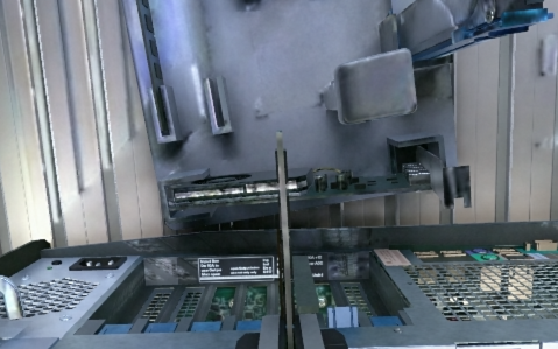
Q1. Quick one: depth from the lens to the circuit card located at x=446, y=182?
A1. Close to 22.3 cm.

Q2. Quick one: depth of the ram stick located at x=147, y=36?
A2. Close to 31.9 cm.

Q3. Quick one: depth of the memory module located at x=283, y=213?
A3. Close to 13.0 cm.

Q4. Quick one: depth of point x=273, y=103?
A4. Close to 34.8 cm.

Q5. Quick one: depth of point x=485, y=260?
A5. Close to 31.8 cm.

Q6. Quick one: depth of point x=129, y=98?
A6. Close to 35.3 cm.

